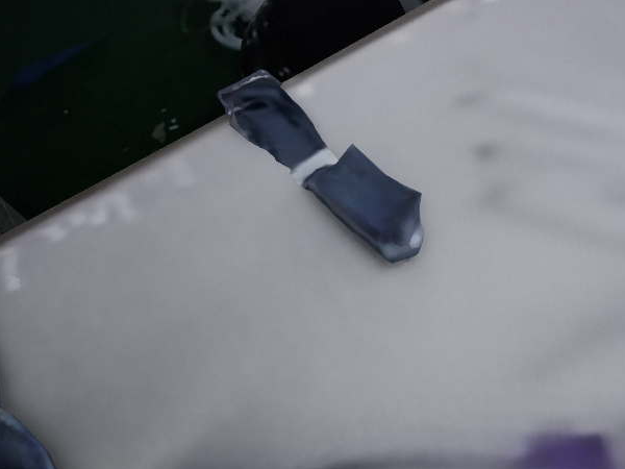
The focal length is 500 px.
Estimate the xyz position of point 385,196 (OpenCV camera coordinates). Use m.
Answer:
(0.055, -0.029, 0.371)

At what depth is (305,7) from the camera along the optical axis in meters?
0.889

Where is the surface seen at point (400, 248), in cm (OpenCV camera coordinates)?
(6.6, 1.0, 37.5)

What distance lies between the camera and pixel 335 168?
1.282 ft

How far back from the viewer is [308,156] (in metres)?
0.438

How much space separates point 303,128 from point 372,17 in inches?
20.68

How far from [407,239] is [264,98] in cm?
19.7

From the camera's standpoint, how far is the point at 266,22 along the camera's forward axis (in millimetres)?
881

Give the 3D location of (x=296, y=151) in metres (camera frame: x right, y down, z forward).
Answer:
(-0.014, -0.073, 0.442)

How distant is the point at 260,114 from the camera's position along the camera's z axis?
45.4cm

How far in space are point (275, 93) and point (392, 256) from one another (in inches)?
7.92

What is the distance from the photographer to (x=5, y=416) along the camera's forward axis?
34.0cm

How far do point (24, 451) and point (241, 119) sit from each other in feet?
0.948

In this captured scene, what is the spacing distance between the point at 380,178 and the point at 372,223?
0.034 metres

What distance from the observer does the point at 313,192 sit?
424 mm

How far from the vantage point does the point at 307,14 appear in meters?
0.881

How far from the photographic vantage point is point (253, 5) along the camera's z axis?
1461 millimetres
